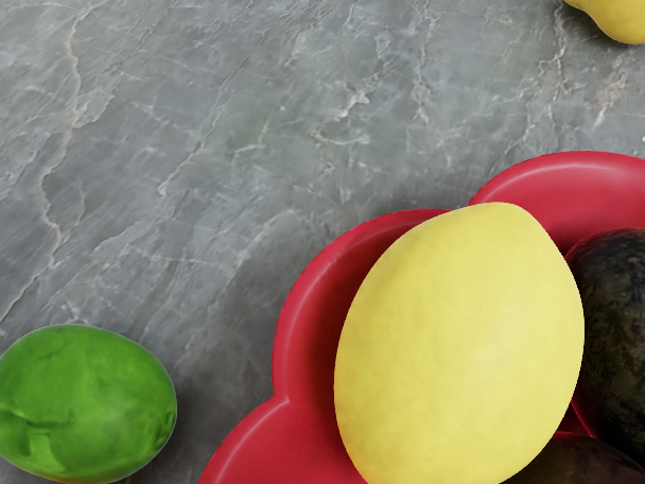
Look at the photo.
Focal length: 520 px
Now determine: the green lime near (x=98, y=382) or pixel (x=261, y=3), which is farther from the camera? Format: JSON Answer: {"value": "pixel (x=261, y=3)"}
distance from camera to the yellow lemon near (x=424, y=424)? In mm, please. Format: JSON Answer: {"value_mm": 124}
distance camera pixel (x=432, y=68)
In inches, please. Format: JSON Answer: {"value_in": 10.8}
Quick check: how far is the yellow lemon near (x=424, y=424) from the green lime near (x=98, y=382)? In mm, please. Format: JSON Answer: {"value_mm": 103}
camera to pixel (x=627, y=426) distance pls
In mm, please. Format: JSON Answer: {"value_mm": 144}
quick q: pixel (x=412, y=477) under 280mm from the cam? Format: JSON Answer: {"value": true}
